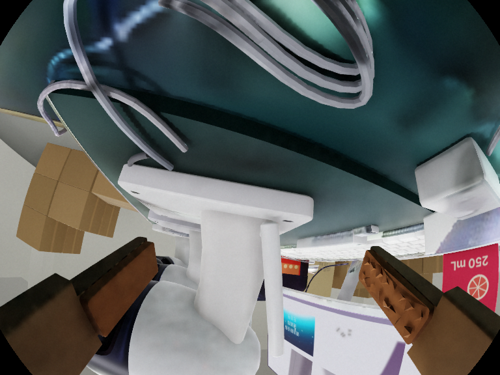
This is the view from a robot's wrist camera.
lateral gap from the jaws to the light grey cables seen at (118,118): Left by 5.9 cm.
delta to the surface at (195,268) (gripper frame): Left by 8.8 cm, down by 12.3 cm, forward by 18.5 cm.
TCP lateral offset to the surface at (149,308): Left by 7.1 cm.
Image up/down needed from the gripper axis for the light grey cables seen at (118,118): Up.
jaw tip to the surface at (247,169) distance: 6.4 cm.
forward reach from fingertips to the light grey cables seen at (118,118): 1.3 cm.
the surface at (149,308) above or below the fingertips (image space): Below.
